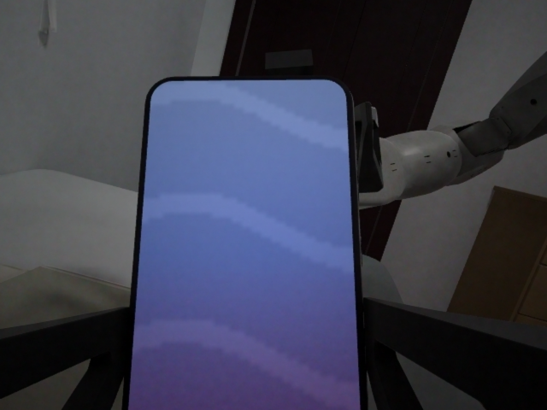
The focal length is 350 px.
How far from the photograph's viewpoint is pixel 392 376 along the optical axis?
87mm

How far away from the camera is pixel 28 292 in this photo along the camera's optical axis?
0.316 metres

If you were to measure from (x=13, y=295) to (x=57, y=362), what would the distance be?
0.989 ft

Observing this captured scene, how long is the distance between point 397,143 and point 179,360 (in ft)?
1.532

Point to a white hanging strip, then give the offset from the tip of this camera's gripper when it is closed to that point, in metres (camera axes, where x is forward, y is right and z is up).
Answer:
(50, 8), offset (0.574, -0.427, 0.422)

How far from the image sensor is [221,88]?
0.115 meters

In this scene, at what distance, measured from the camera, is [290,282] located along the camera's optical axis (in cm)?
10.2

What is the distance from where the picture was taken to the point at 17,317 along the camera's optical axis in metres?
0.281

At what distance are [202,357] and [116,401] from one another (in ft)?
0.585

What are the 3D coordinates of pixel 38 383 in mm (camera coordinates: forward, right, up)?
(227, -153, -117)

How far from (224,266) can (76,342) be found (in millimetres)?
41

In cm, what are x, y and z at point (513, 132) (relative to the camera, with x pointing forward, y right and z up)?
(60.2, 41.5, 12.5)

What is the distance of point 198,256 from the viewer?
0.342 ft

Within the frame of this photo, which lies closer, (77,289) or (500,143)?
(77,289)

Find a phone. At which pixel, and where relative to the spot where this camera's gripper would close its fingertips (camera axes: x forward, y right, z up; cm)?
(290, 301), offset (-0.6, 1.3, 0.8)

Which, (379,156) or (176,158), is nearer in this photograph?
(176,158)

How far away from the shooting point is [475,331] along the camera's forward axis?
5.0 centimetres

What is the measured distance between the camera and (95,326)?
0.278 feet
